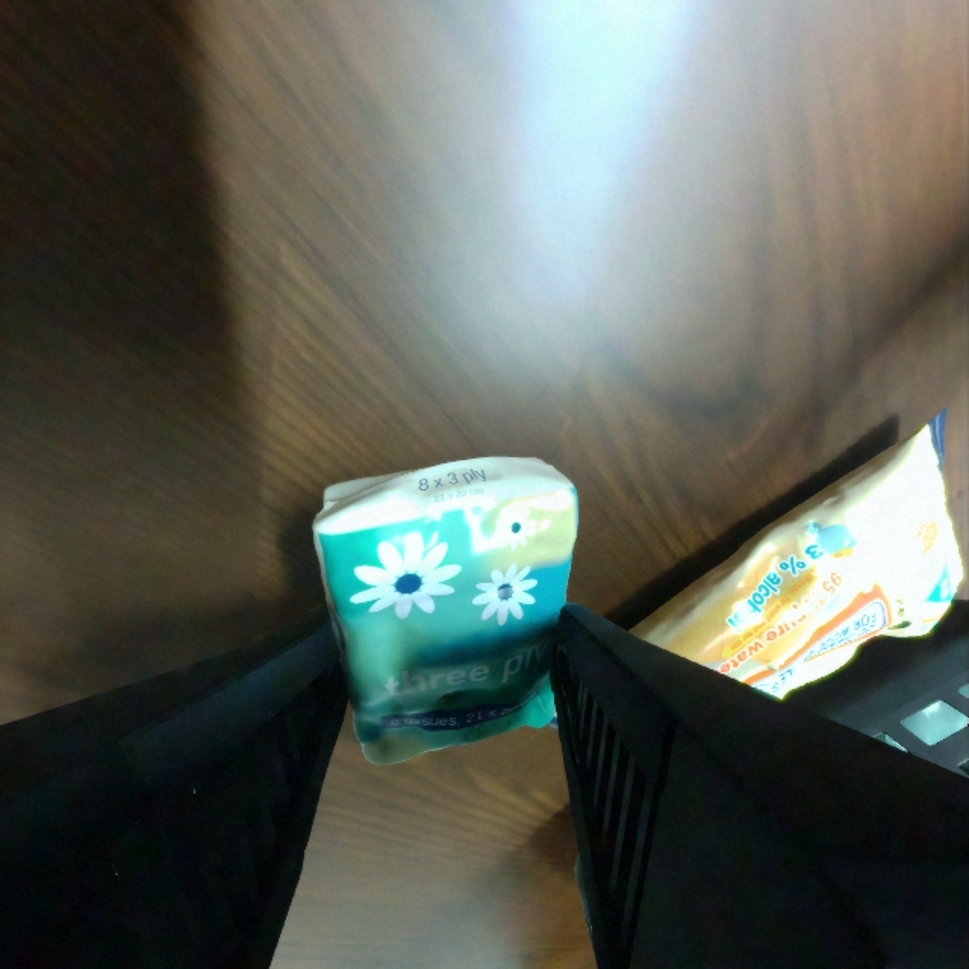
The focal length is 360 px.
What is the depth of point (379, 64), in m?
0.077
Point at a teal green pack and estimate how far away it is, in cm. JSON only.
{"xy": [400, 553], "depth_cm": 6.0}
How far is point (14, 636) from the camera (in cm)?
11.1
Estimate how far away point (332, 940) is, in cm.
26.0
